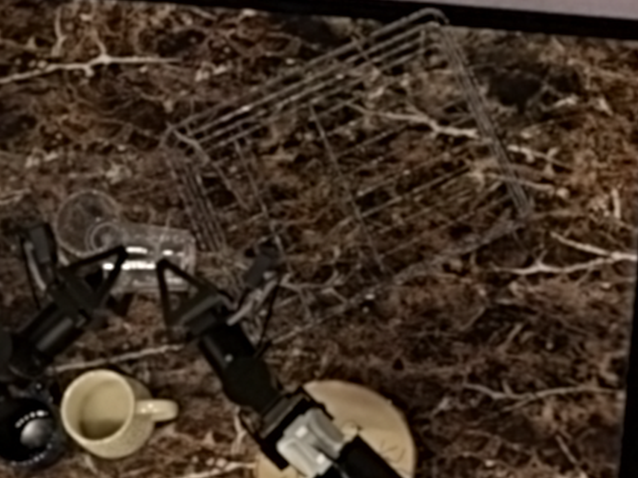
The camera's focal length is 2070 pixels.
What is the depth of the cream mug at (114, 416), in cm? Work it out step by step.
Real span ≈ 12.1 cm
Edges: (68, 389), (148, 436)
Span in the image = √((148 − 68)² + (436 − 389)²) = 93 px
Depth = focal length × real span ÷ span in the image = 2070 × 12.1 ÷ 93 = 269.3 cm
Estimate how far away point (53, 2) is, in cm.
284.4
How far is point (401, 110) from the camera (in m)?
2.759
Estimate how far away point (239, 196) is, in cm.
273.2
